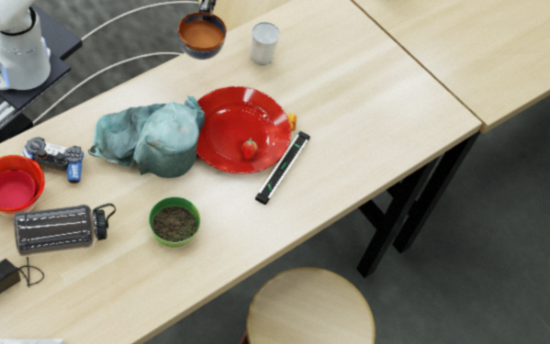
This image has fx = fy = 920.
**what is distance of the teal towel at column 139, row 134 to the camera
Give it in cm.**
220 centimetres

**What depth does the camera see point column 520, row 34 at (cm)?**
262 centimetres

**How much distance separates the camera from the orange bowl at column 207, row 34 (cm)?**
232 centimetres

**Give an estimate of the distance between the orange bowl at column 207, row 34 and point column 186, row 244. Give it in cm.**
55 centimetres

